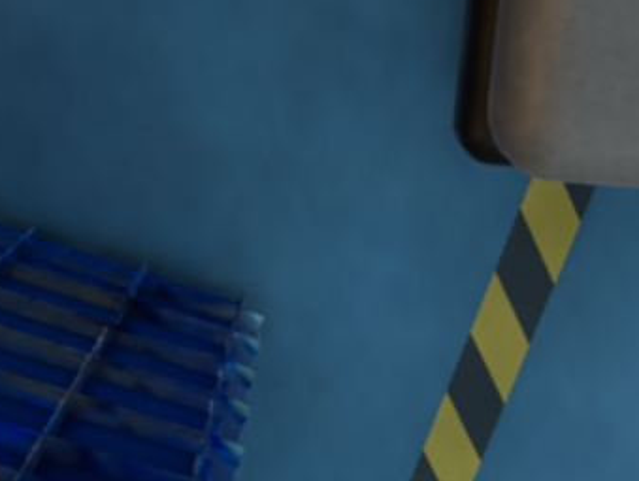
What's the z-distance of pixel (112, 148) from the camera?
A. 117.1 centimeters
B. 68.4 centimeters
B. 68.4 centimeters
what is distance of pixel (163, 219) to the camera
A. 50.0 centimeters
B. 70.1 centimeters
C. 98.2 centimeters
B. 70.1 centimeters
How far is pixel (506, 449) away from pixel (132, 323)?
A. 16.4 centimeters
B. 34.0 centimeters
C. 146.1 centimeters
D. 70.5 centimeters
B. 34.0 centimeters
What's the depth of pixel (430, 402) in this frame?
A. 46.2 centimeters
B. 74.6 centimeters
B. 74.6 centimeters
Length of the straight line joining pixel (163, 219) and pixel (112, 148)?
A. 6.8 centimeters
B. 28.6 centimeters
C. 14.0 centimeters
A. 6.8 centimeters
